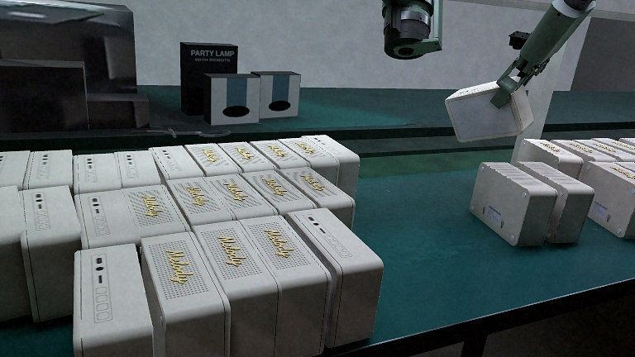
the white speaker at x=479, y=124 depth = 89.2cm
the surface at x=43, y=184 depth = 56.1cm
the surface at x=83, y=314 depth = 34.7cm
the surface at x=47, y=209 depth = 49.8cm
